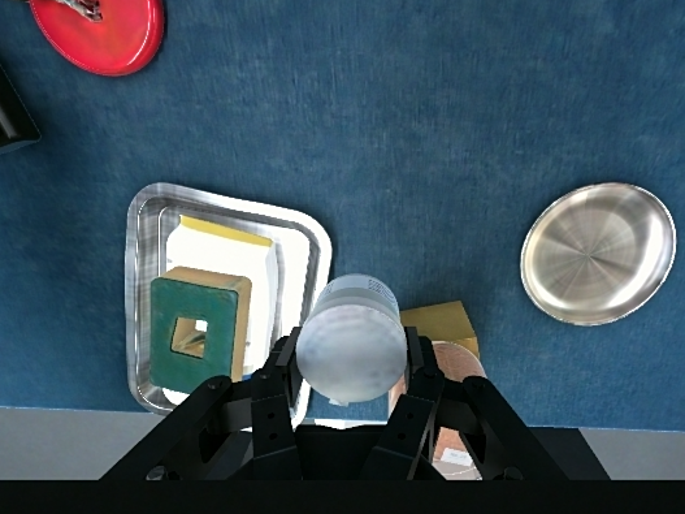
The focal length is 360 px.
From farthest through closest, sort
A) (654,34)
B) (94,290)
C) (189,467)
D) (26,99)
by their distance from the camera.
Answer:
1. (94,290)
2. (26,99)
3. (654,34)
4. (189,467)

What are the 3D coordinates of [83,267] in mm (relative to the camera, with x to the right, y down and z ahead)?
(-249, 10, 380)

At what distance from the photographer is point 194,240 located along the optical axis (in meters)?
0.304

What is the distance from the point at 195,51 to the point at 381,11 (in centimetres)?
15.3

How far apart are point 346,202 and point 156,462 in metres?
0.246

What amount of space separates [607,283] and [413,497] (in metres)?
0.384

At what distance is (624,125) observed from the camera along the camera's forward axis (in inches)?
10.78

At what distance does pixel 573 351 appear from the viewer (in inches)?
13.70

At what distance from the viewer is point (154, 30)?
0.943 ft

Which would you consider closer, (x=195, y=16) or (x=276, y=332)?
(x=195, y=16)

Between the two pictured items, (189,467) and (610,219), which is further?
(610,219)

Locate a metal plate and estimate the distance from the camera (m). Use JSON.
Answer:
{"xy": [568, 279], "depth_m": 0.321}

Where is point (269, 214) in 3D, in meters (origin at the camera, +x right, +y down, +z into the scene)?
(-0.061, -0.038, 0.321)

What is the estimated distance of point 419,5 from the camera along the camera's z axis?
0.875 feet

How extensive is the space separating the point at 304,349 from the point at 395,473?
8.0cm

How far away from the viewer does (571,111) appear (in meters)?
0.276

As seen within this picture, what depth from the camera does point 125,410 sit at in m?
0.437

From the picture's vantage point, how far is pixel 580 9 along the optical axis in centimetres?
25.2
